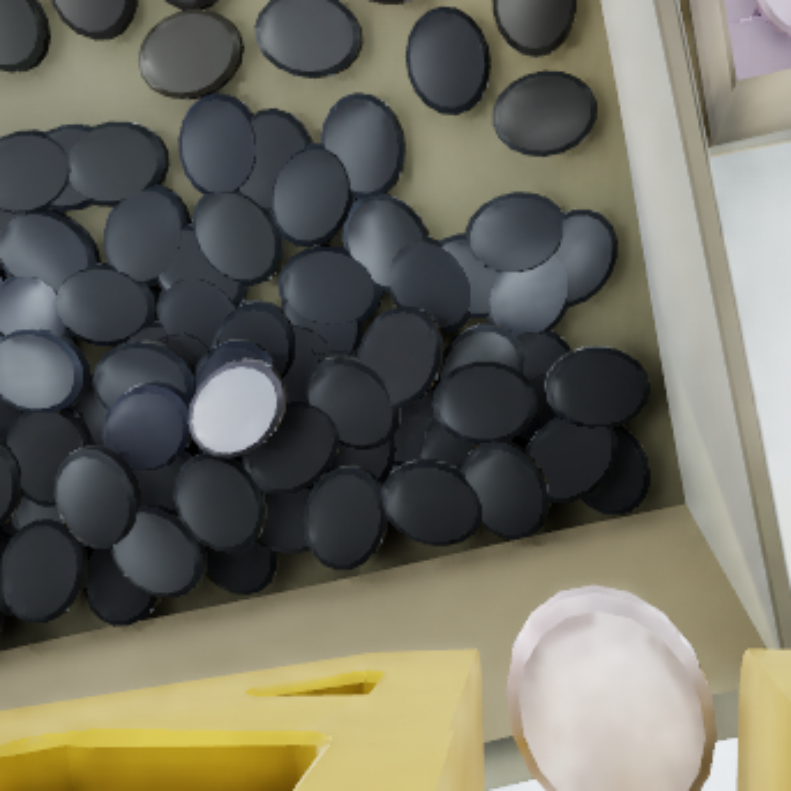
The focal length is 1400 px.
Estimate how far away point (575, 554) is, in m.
0.162
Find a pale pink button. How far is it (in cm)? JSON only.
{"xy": [614, 750], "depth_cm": 7.0}
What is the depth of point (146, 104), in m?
0.171
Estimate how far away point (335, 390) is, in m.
0.169
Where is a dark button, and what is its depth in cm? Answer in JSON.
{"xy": [556, 100], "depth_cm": 16.8}
